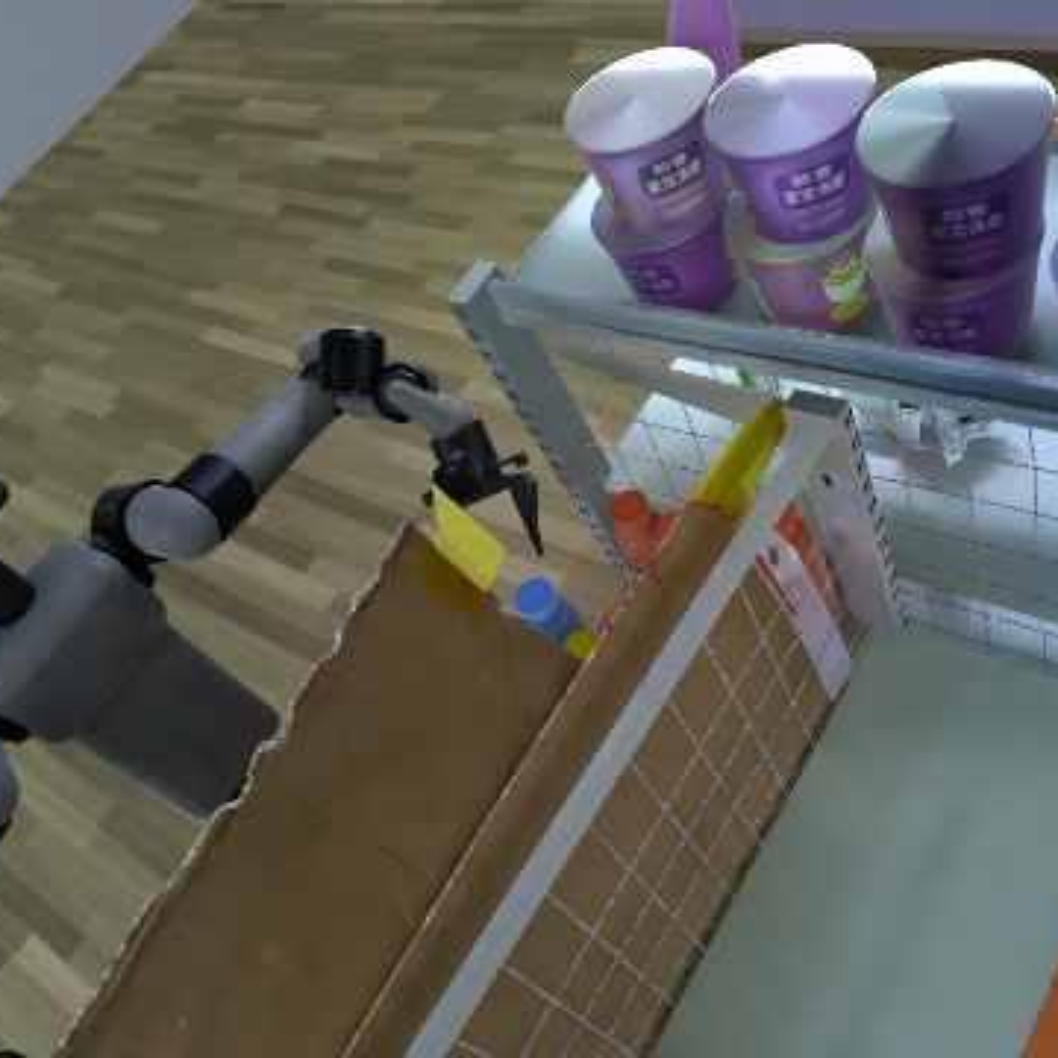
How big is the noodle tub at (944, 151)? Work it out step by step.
Physical size ≈ 15.8 cm
Opposite edges: (934, 67), (1011, 264)
Apparent size = √((1011 - 934)² + (264 - 67)²) = 212 px
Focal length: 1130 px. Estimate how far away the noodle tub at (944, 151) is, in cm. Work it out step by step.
Distance from the camera = focal length × physical size / apparent size = 1130 × 15.8 / 212 = 84.2 cm
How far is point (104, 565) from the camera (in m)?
1.23
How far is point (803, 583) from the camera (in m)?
1.14
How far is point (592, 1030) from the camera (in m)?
1.02
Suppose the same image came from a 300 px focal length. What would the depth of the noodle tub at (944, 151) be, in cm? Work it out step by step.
Distance from the camera = focal length × physical size / apparent size = 300 × 15.8 / 212 = 22.4 cm
